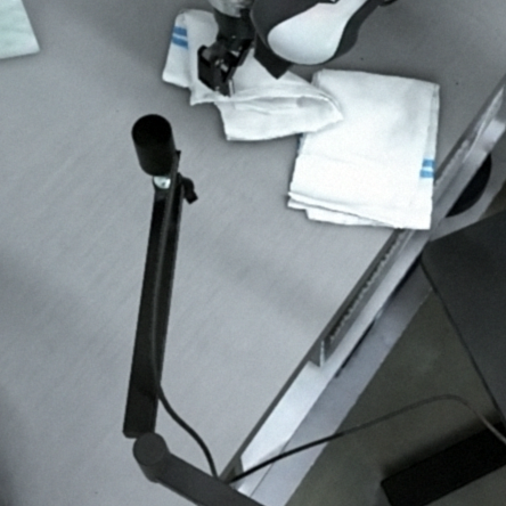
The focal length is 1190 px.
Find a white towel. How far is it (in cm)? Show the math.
Position in the image: (341, 176)
Endpoints: (298, 143), (435, 154)
Apparent size = √((435 - 298)² + (154 - 143)²) = 137 px
Actual size ≈ 16.0 cm
Depth = focal length × actual size / apparent size = 1190 × 16.0 / 137 = 139.0 cm
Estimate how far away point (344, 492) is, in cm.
213.6
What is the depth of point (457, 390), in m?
2.228
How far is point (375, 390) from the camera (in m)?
2.222
